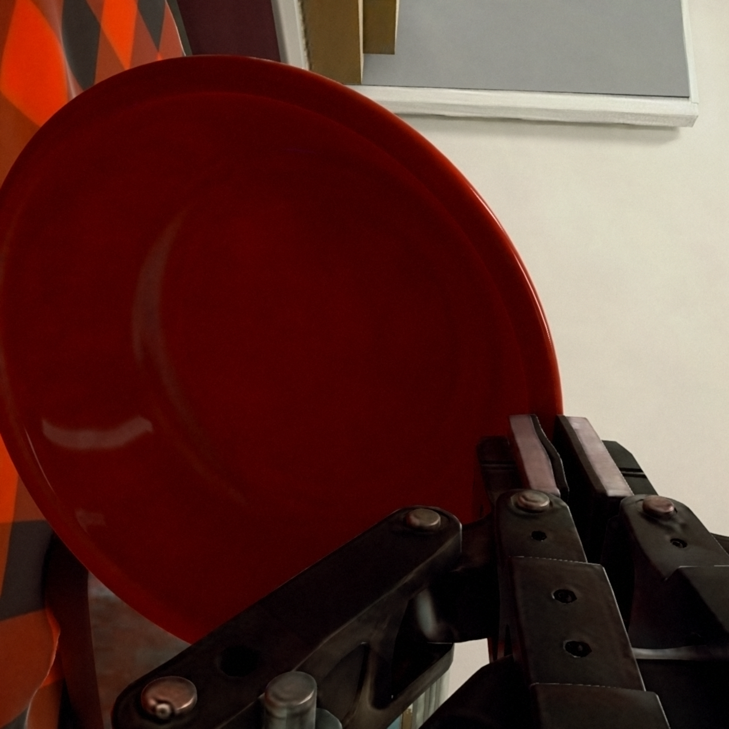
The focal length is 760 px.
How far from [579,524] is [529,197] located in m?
1.01

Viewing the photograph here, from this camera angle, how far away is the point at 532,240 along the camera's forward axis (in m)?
1.06

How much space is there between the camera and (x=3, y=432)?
22.2cm

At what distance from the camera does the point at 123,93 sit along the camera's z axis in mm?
173

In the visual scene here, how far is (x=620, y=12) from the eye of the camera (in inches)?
46.40

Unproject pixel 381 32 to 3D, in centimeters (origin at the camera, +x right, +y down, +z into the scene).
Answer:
(2.4, -46.6, 107.1)

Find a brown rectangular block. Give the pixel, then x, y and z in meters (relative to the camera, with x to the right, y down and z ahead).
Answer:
(379, 21), at (0.021, -0.477, 1.060)

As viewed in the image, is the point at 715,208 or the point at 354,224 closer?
the point at 354,224

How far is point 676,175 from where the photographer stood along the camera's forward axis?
110.3 centimetres

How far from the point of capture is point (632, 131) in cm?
113.8

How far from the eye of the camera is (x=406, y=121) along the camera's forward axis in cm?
115.5

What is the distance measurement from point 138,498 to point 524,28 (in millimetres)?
1128

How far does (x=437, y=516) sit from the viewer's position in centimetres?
11.6

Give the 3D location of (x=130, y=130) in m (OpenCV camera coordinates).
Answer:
(-0.058, -0.058, 0.190)

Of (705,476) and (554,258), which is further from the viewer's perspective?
(554,258)

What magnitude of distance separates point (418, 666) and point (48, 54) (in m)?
0.30

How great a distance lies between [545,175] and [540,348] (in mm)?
1016

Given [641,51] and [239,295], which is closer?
[239,295]
